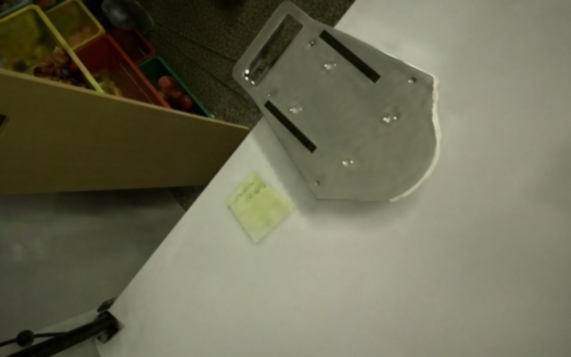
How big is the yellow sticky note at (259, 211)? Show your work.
Real span ≈ 7.7 cm
Endpoints: (237, 189), (274, 226)
Span in the image = sqrt((274 - 237)^2 + (226 - 189)^2) = 52 px
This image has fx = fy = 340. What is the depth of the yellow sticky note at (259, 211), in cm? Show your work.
Distance = focal length * real span / span in the image = 340 * 7.7 / 52 = 50.3 cm
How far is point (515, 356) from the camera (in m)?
0.360
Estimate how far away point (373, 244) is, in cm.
42.1
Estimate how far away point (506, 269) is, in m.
0.363
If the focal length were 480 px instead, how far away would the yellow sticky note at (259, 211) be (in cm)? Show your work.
Distance = focal length * real span / span in the image = 480 * 7.7 / 52 = 71.1 cm
